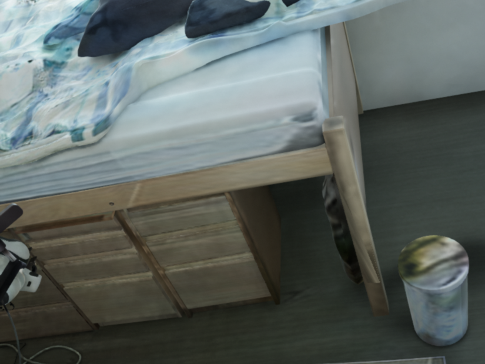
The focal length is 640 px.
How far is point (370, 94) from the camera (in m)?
3.430
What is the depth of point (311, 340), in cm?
256.1
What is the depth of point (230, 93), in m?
1.971
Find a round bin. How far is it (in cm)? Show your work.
Position in the image: (446, 271)
Edge pixels: (405, 290), (467, 290)
Size in pixels = 467 - 405 = 62 px
Physical size ≈ 21.4 cm
Depth = focal length · physical size / size in pixels = 640 · 21.4 / 62 = 220.9 cm
